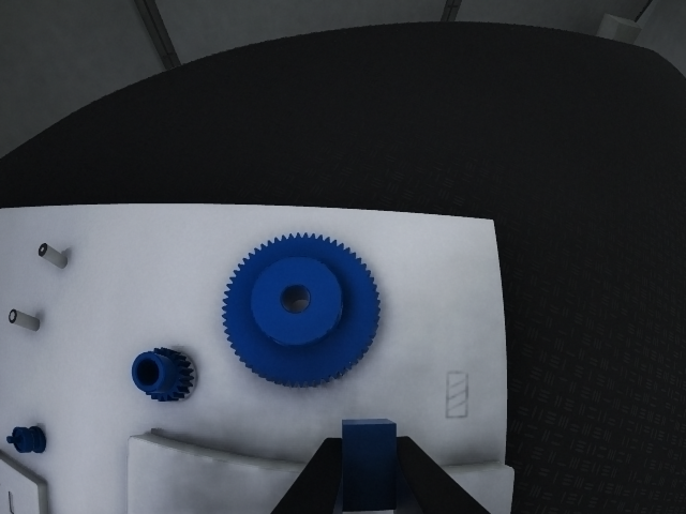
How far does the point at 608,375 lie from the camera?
0.126m

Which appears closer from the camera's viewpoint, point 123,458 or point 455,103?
point 123,458

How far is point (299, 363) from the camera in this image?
11.8cm

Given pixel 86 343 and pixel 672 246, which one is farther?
pixel 672 246

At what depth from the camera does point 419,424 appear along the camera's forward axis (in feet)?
0.385

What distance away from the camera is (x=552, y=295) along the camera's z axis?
144 mm

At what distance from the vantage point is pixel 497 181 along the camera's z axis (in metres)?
0.170

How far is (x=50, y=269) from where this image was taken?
14.2 centimetres

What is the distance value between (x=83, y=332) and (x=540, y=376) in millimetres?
221

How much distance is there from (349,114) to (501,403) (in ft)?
0.566

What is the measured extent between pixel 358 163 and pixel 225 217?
7.4cm

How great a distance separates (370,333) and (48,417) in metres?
0.170

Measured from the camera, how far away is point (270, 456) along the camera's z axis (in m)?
0.112

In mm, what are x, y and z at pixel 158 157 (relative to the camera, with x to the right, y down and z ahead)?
(-113, -60, 177)

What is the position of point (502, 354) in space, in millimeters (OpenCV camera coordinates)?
(68, 42, 127)

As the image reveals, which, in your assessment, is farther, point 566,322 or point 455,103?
point 455,103

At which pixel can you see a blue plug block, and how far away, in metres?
(360, 464), 0.064 metres

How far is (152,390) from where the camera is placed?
4.02 inches
